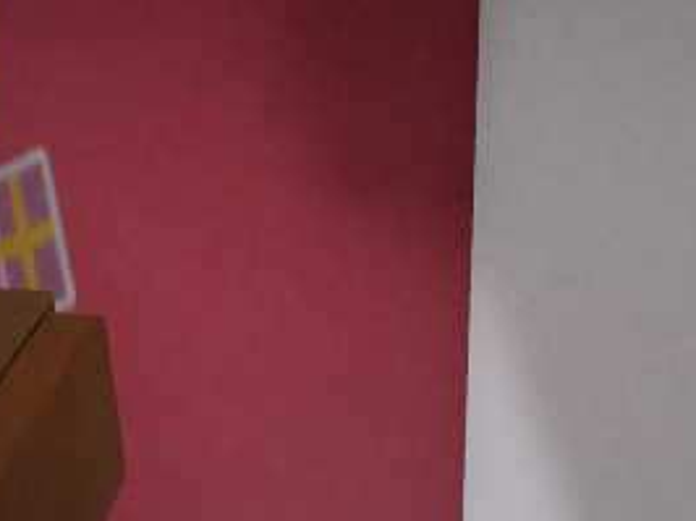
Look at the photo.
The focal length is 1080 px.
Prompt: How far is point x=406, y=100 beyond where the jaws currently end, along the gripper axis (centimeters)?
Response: 3.1

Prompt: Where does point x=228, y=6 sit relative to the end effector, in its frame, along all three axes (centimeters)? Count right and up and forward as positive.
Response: [-2.1, +1.3, +4.3]

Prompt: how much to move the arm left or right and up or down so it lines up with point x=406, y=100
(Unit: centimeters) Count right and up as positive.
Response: [-0.5, +0.9]

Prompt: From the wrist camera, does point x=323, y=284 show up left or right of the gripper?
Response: left

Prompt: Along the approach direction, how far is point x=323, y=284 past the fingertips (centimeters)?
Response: 2.8

